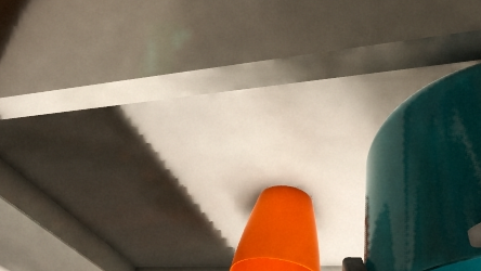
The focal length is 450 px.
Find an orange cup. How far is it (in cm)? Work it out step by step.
Position in the image: (285, 222)
Edges: (240, 240), (318, 240)
Apparent size = 318 − 240 = 78 px
True size ≈ 6.7 cm
Distance from the camera = focal length × true size / apparent size = 450 × 6.7 / 78 = 38.7 cm
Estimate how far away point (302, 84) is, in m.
0.305
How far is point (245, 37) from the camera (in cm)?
18.4
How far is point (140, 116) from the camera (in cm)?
35.3
